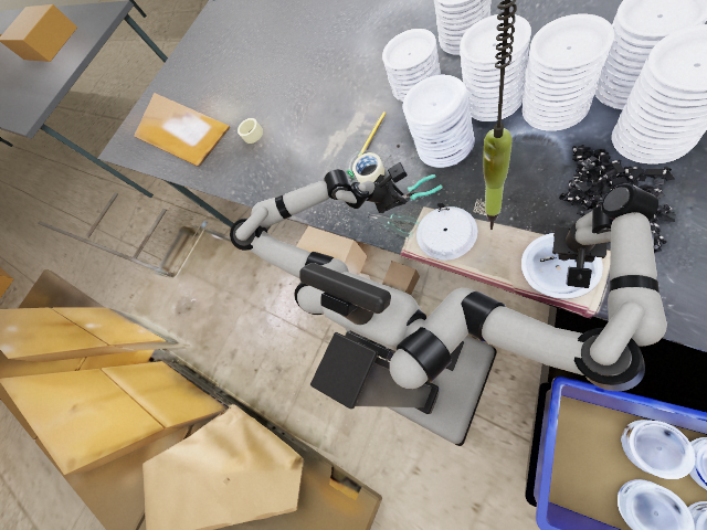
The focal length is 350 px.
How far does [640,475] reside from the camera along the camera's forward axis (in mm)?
1179

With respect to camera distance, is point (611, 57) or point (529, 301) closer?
point (611, 57)

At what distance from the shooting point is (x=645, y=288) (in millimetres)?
537

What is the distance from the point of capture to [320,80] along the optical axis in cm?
149.2

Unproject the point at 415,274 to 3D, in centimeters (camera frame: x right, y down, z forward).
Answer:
(35.4, 5.3, 196.0)

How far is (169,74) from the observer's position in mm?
1954

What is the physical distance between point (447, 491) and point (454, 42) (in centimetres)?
188.8

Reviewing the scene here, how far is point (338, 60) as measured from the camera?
1.501m

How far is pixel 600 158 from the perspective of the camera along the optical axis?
94.0cm

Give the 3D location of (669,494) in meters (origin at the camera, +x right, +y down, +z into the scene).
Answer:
(0.978, 0.708, 1.067)

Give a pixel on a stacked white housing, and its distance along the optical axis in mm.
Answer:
(645,131), 829 mm

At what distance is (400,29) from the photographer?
4.725 feet

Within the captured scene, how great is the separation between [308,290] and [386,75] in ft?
3.331

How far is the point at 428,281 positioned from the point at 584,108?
3.920ft

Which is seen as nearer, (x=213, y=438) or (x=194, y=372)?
(x=213, y=438)

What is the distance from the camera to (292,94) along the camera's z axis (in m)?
1.522

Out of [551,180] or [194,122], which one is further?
[194,122]

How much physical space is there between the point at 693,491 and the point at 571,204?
1.052 metres
